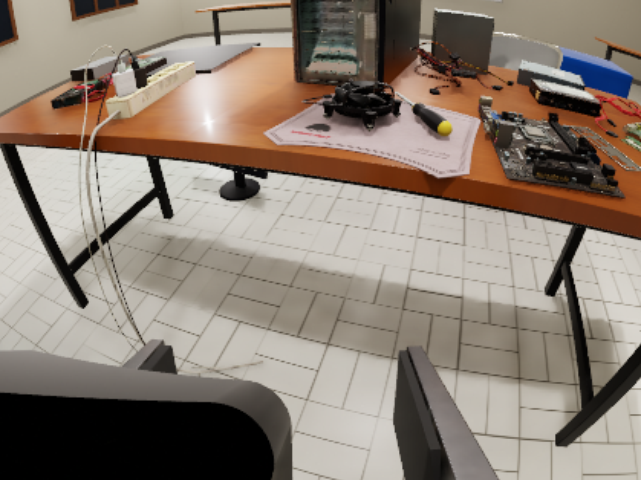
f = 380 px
Distance to the silver hard disk drive at x=559, y=98 exceeds distance to the point at x=401, y=413 by how much, in mm? Tell me briefly. -> The silver hard disk drive at x=559, y=98 sits 537 mm further back.
Which is nearer to us in this shot, the white power strip at x=156, y=89 or the black motherboard at x=519, y=158? Tell me briefly. -> Pretty sure it's the black motherboard.
Could you tell me how far apart the white power strip at x=156, y=89 and the point at x=530, y=40 really are, in mm? Tell me briefly. -> That's roughly 1463 mm.
